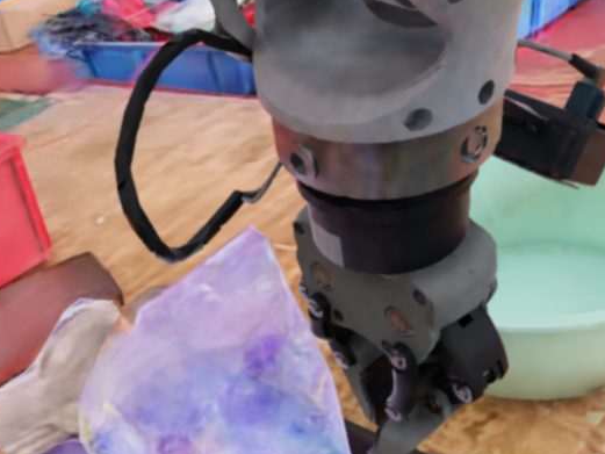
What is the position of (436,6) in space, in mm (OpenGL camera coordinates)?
(33, 54, -231)

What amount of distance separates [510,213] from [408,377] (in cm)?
45.1

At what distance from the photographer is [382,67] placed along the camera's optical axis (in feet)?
0.917

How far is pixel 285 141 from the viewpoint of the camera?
0.292 metres

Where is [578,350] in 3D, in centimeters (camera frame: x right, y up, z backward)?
(16.6, -7.5, -55.7)

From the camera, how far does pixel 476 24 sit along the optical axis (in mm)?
245

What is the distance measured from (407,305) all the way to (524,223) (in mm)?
467

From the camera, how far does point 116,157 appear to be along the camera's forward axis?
0.299 m

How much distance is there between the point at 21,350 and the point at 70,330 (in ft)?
0.593

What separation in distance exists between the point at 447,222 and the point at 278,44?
81 millimetres

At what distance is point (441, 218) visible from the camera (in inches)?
12.04

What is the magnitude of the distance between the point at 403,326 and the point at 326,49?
10.4cm

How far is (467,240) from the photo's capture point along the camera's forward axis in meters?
0.324

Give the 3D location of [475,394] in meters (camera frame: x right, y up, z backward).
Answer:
(0.063, -0.062, -0.336)

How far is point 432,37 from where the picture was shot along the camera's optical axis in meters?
0.290

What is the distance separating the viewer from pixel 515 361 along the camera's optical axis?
572 mm

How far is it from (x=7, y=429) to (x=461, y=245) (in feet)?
1.161

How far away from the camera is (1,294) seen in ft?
2.744
